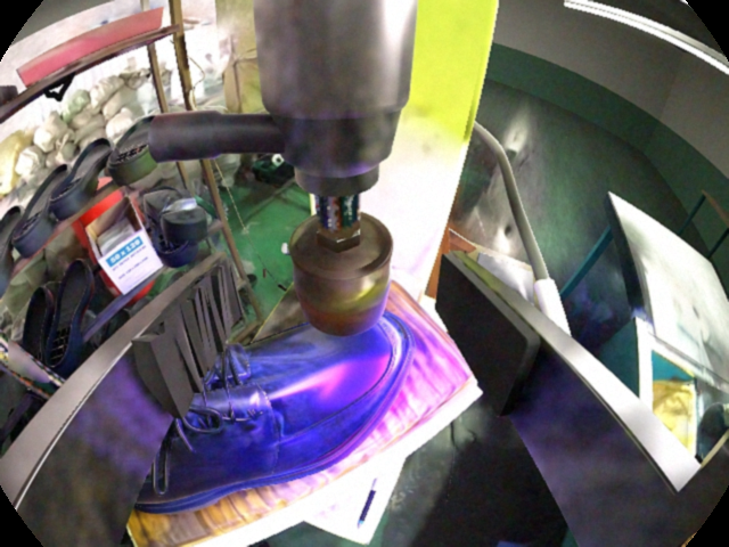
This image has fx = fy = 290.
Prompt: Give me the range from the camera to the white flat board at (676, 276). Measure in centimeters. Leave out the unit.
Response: 59.3

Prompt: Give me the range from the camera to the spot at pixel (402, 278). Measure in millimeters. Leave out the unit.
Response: 404

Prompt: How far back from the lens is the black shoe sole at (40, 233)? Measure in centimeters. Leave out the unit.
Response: 22.6

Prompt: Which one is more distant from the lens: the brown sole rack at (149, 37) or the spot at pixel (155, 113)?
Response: spot at pixel (155, 113)

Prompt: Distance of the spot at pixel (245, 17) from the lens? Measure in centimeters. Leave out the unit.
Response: 115.6

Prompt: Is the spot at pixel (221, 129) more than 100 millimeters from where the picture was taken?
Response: no

